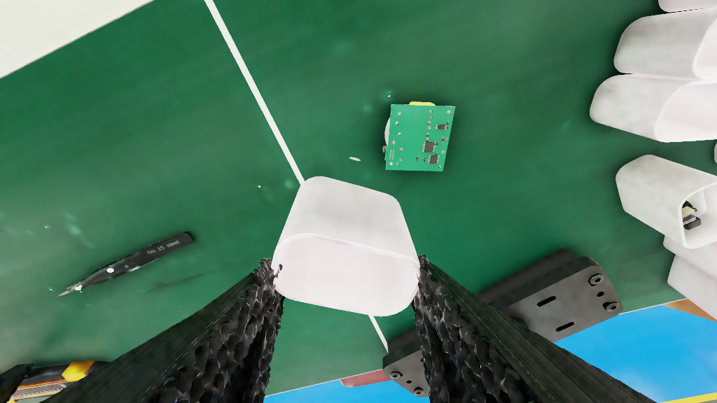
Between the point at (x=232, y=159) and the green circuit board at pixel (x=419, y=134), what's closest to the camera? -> The green circuit board at pixel (x=419, y=134).
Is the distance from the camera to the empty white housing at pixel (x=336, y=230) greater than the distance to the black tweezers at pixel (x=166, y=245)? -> No.
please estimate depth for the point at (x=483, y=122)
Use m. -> 0.173m.
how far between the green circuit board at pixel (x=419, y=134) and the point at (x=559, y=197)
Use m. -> 0.124m.
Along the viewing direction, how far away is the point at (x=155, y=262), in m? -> 0.221m.
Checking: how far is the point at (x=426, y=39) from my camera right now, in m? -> 0.151m.
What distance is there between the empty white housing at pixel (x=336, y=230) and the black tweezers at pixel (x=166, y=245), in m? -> 0.189m.
